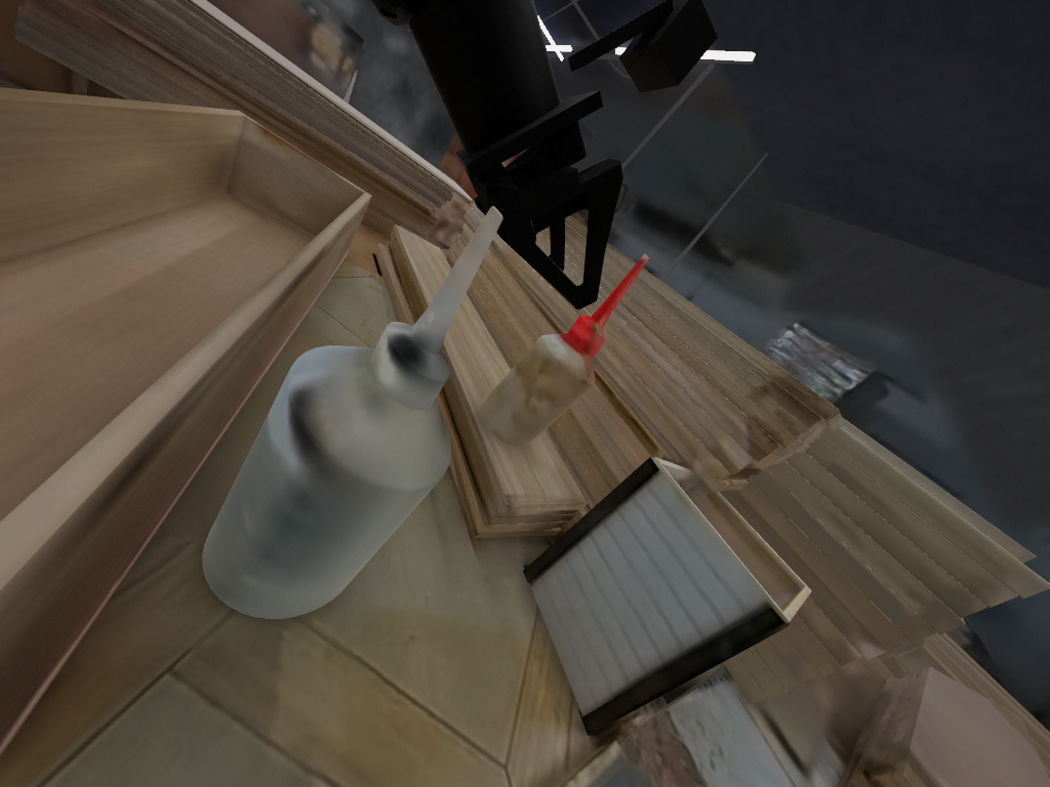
**Question:** How about the white glue bottle located at (313,502), does it exceed 30 millimetres across? (Y/N)
**Answer:** Y

**Question:** Teleop here, how wide is the red nozzle glue bottle located at (548,388) so I can set the jaws? Tell me briefly.
**Answer:** About 56 millimetres across.

**Question:** ok so the red nozzle glue bottle located at (548,388) or the white slatted box located at (659,597), which is the big one
Tell me briefly.
**Answer:** The white slatted box, by longest dimension.

**Question:** Give the depth of the white glue bottle located at (313,502) relative to the camera. Tell me briefly.
**Answer:** It's 128 millimetres away.

**Question:** depth of the red nozzle glue bottle located at (548,388)
Tell me briefly.
**Answer:** That's 264 millimetres.

